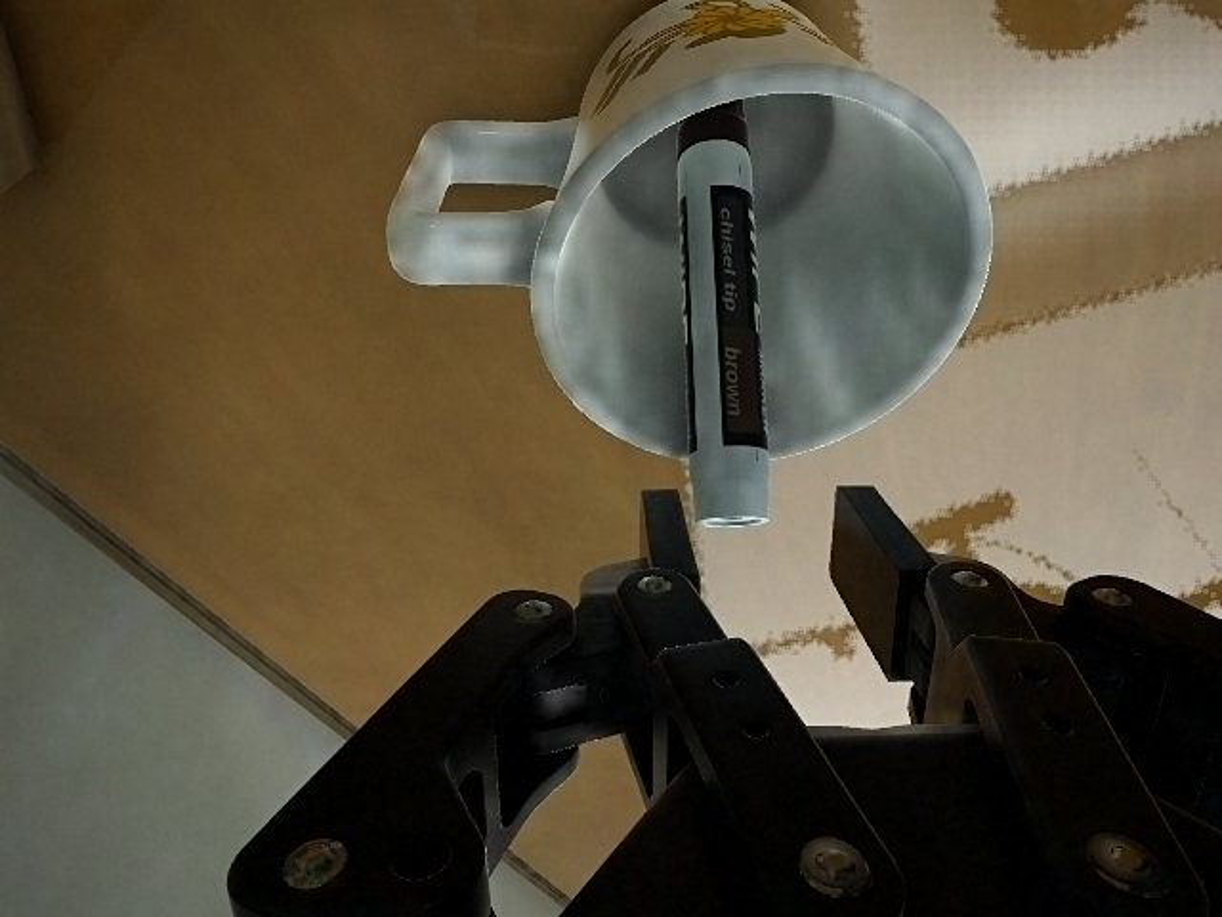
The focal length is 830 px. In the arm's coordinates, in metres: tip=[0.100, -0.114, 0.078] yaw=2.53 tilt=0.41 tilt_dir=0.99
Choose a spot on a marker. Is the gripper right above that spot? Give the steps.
Marker: at (722, 430)
Where the gripper would land: (742, 474)
Error right in the picture ~ -0.003 m
Error up in the picture ~ 0.005 m
Picture right, in the arm's axes = (cos(yaw), sin(yaw)) = (cos(2.53), sin(2.53)) = (-0.819, 0.574)
Picture up, in the arm's axes = (-sin(yaw), cos(yaw)) = (-0.574, -0.819)
Move = error right * picture right + error up * picture up = -0.003 * (-0.819, 0.574) + 0.005 * (-0.574, -0.819) = (0.000, -0.006) m
Target = tip + move = (0.100, -0.114) + (0.000, -0.006) = (0.100, -0.120) m
Length of the move = sqrt(0.000**2 + (-0.006)**2) = 0.006 m
Lined up (within 0.02 m)? 0.006 < 0.02, so yes
